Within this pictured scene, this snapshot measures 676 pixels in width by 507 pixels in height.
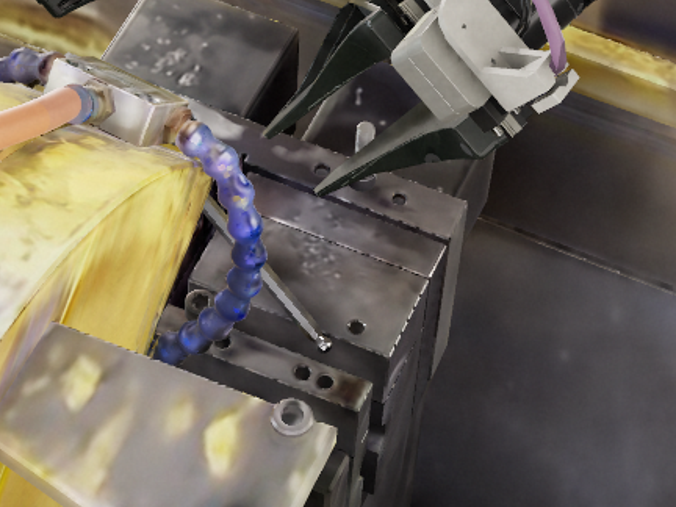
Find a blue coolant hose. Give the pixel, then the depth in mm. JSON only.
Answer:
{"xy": [215, 161], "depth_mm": 1052}

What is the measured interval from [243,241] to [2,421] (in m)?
0.183

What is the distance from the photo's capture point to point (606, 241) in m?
1.660

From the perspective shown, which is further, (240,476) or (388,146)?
(388,146)

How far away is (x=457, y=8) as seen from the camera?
1083mm

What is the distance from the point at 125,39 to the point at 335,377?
26.5cm

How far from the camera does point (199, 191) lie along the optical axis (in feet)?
3.537

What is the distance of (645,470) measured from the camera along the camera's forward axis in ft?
5.542

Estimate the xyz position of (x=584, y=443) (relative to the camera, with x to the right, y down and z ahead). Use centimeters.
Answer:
(16.8, 13.0, 169.8)

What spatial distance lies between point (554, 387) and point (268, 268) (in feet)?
1.476

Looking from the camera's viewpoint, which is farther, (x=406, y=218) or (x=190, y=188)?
(x=406, y=218)

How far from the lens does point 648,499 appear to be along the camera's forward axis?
66.62 inches

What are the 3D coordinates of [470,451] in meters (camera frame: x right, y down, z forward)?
(0.091, 0.137, 1.721)

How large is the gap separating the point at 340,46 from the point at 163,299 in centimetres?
16.0

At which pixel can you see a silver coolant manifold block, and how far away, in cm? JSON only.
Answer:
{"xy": [143, 130], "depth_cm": 104.1}

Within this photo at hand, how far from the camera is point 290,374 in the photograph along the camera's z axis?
1267 mm

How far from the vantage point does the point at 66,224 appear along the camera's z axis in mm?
945

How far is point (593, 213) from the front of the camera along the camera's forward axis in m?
1.642

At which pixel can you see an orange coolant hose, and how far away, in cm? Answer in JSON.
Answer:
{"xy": [38, 115], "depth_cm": 98.3}

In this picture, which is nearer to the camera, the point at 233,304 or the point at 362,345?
the point at 233,304
